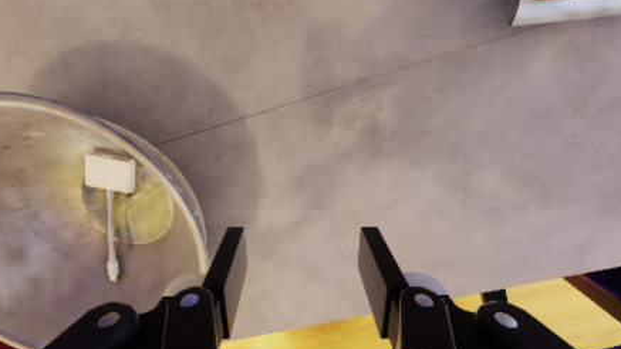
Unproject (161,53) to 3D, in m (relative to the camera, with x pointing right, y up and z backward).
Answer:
(-0.110, 0.089, -0.193)

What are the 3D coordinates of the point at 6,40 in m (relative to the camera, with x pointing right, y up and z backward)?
(-0.225, 0.099, -0.188)

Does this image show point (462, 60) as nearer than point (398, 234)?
Yes

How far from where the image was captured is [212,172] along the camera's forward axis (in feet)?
0.738

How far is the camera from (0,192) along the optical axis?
19.5cm

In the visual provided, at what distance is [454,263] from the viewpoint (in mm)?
258

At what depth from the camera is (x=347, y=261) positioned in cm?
25.7

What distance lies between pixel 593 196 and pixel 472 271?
0.111 meters

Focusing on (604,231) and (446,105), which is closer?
(446,105)

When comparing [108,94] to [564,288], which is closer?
[108,94]

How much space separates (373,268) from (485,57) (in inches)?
7.21

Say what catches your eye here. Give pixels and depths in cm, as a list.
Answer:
- white adapter (104, 166): 20.5 cm

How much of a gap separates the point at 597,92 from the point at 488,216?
0.114 meters

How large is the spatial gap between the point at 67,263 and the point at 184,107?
17.7cm

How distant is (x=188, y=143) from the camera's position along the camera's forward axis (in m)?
0.216

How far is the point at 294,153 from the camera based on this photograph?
22.1 centimetres

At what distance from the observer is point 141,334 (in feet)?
0.221

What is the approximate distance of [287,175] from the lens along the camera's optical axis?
8.93 inches
